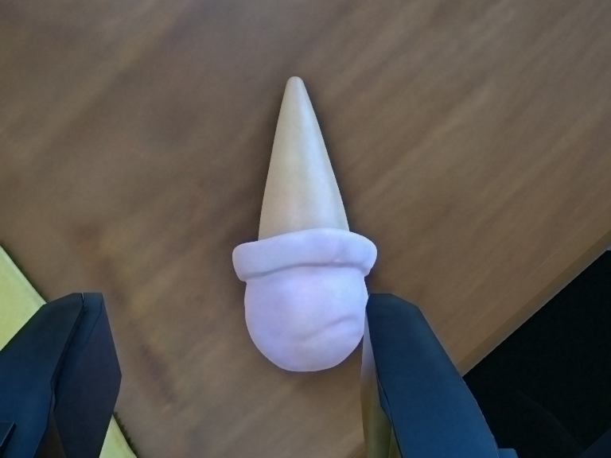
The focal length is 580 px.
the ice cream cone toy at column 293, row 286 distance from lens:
15.2 centimetres
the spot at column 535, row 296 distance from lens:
19.3 centimetres
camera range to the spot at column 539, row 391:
45.0 centimetres
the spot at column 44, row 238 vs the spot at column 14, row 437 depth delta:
10.2 centimetres
